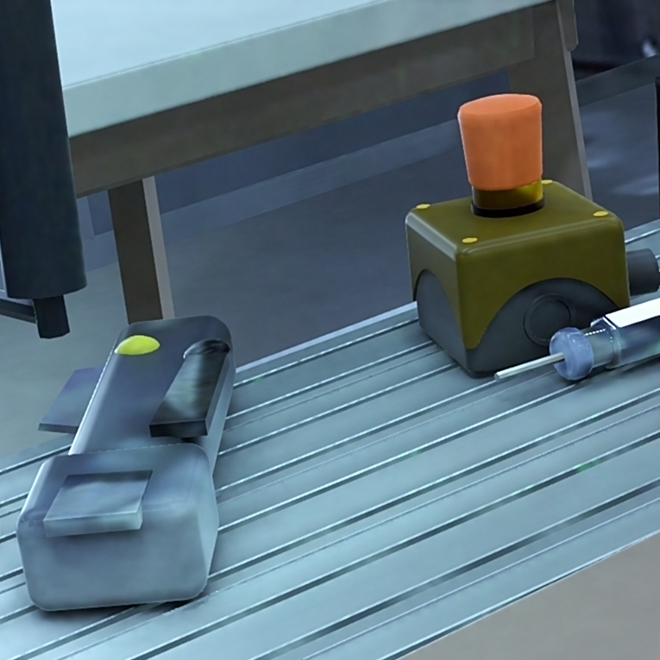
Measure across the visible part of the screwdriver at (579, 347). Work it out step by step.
True size ≈ 1.9 cm
Edges: (573, 327), (588, 373)
Size in pixels = √((588 - 573)² + (373 - 327)²) = 48 px
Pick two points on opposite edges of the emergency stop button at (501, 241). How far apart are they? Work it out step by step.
True size ≈ 8.2 cm
Edges: (416, 305), (571, 189)
Size in pixels = √((571 - 416)² + (305 - 189)²) = 194 px
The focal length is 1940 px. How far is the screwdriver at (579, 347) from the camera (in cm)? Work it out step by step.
Distance = focal length × true size / size in pixels = 1940 × 1.9 / 48 = 76.8 cm
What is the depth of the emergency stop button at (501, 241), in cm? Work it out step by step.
Distance = focal length × true size / size in pixels = 1940 × 8.2 / 194 = 82.0 cm
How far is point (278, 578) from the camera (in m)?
0.66
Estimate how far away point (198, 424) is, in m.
0.69
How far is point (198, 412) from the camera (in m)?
0.70
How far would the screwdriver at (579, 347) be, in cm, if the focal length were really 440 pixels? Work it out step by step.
Distance = focal length × true size / size in pixels = 440 × 1.9 / 48 = 17.4 cm
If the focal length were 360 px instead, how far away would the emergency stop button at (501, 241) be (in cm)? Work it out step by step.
Distance = focal length × true size / size in pixels = 360 × 8.2 / 194 = 15.2 cm
